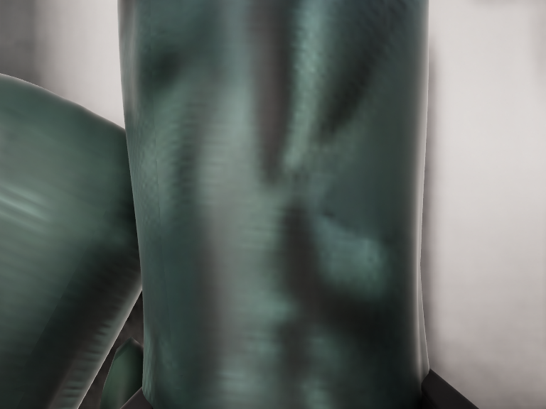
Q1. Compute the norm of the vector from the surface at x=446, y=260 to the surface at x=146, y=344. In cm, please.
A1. approx. 7.8cm

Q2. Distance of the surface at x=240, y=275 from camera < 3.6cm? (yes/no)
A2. no

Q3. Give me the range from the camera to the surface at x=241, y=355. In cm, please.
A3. approx. 8.2cm

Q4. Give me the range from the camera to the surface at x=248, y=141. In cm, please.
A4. approx. 8.6cm

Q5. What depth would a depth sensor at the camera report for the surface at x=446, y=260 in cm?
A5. approx. 13.9cm

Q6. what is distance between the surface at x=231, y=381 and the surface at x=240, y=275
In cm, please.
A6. approx. 1.5cm

